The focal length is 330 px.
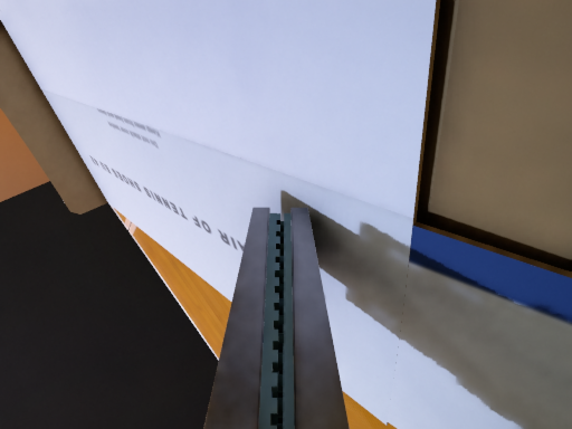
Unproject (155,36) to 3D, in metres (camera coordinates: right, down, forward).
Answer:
(-0.040, -0.055, 0.101)

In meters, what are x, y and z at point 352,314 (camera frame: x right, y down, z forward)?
(0.022, 0.033, 0.108)

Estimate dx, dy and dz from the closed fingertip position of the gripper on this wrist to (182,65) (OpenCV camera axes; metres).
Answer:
(-0.030, -0.054, 0.001)

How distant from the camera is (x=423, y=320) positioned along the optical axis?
0.085 metres

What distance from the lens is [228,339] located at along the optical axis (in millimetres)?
64

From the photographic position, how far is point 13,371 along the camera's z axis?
92.9 centimetres

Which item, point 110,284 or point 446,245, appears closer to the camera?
point 446,245

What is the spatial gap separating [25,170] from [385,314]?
1605 millimetres

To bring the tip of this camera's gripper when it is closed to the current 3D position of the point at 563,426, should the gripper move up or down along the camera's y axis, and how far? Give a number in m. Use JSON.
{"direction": "down", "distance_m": 0.039}

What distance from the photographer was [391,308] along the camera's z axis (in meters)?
0.091

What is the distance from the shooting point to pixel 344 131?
0.228ft

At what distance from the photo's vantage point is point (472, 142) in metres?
0.059

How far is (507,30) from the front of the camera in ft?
0.154

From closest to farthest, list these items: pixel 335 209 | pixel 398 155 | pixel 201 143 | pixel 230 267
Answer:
1. pixel 398 155
2. pixel 335 209
3. pixel 201 143
4. pixel 230 267

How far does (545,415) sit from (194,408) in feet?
4.195

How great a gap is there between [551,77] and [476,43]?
12mm

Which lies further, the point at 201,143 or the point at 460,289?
the point at 201,143

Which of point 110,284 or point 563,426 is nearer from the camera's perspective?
point 563,426

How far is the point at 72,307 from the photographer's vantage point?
3.361 feet

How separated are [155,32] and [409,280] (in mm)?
103

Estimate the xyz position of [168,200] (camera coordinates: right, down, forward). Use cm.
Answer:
(-6.6, -0.8, 18.3)

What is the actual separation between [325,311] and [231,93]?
62mm

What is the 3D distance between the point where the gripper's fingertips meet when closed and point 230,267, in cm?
7.8

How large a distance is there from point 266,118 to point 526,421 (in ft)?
0.326

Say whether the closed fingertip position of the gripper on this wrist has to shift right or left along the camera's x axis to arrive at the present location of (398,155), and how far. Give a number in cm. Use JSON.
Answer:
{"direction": "right", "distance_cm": 2.3}

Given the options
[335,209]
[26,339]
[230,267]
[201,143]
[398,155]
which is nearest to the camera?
[398,155]

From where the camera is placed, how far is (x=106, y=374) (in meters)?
1.030
